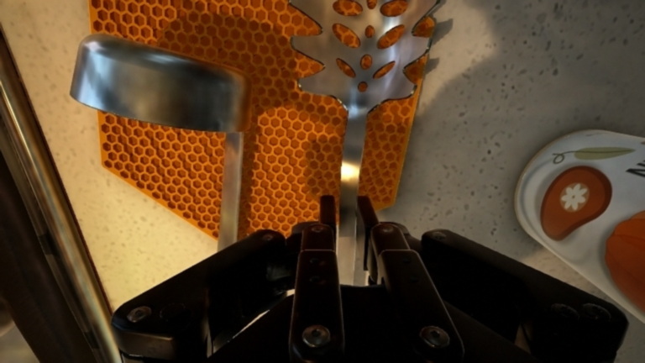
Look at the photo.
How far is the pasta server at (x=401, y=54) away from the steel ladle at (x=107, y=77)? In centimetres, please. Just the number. 11.7
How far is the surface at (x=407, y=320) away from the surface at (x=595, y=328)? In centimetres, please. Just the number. 4.5
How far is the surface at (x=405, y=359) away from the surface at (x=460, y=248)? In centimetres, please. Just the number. 5.2
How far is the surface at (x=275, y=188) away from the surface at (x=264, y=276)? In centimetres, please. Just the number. 7.4
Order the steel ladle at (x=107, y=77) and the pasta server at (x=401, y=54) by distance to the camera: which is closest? steel ladle
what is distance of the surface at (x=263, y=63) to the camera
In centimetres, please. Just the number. 16.2
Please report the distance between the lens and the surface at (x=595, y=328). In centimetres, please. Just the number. 7.5
